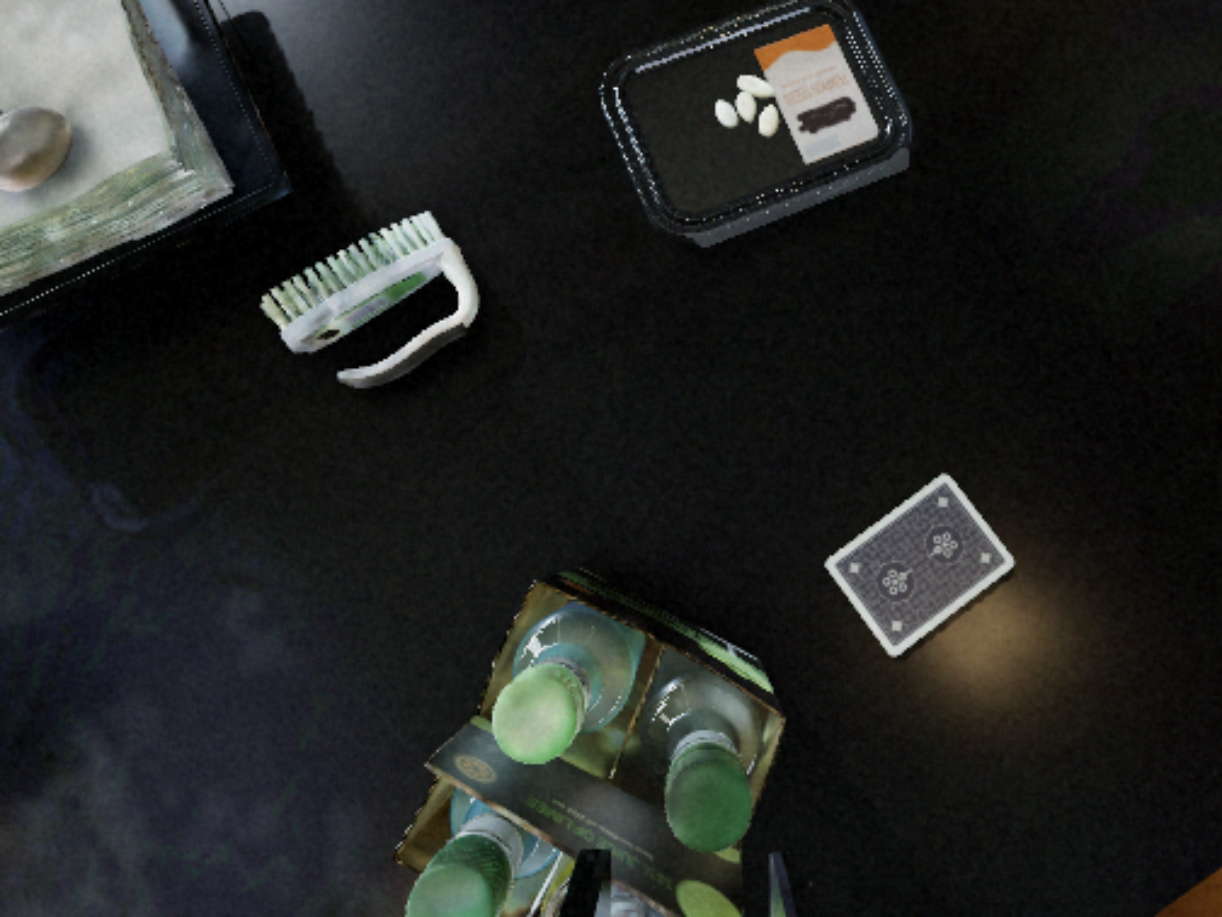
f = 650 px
the plastic tray located at <842, 83> how wide
I need it in centimeters. A rough figure will do. Digits only.
=> 18
Estimate the single playing card located at <903, 568>'s real width, not how big it looks in the image. I need it in centimeters. A rough figure will do. Digits only.
=> 9
I want to know how far the white scrubbing brush is from the camera. I need it in centimeters. A rough figure will do. Digits only.
=> 34
